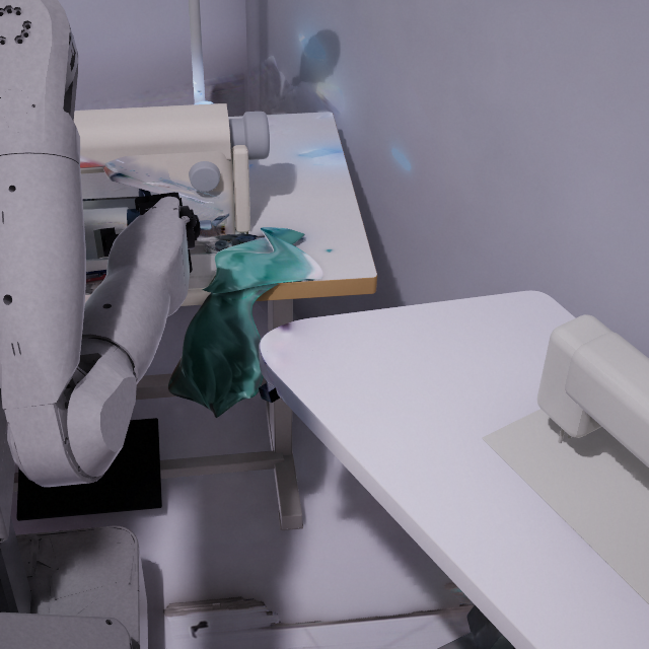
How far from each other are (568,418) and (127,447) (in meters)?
1.214

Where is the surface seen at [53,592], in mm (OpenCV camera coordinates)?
(-480, 474, 1938)

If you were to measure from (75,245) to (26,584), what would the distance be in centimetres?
94.9

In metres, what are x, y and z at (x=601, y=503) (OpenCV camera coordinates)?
(0.371, 0.239, 1.467)

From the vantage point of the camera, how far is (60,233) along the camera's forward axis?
1.140 m

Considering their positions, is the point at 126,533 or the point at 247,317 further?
the point at 126,533

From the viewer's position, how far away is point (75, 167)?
46.33 inches

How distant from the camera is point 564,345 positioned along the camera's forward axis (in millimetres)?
1403

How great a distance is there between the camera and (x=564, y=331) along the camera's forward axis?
1411 mm

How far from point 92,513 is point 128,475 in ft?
0.363

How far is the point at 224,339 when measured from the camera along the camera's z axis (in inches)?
71.50

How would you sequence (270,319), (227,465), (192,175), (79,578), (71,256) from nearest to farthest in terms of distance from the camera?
(71,256) → (192,175) → (79,578) → (270,319) → (227,465)

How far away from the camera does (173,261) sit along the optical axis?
4.624ft

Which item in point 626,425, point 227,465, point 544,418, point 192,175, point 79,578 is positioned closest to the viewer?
point 626,425

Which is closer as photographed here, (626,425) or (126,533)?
(626,425)

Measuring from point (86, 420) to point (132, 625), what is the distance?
0.859 meters

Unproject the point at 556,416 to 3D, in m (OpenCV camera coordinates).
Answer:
(0.310, 0.123, 1.469)

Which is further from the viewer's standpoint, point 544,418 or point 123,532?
point 123,532

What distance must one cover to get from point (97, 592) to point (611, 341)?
1.045 meters

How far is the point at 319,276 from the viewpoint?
5.968 ft

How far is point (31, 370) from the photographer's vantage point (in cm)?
112.5

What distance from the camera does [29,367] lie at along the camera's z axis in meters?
1.125

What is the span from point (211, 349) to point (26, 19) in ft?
2.524
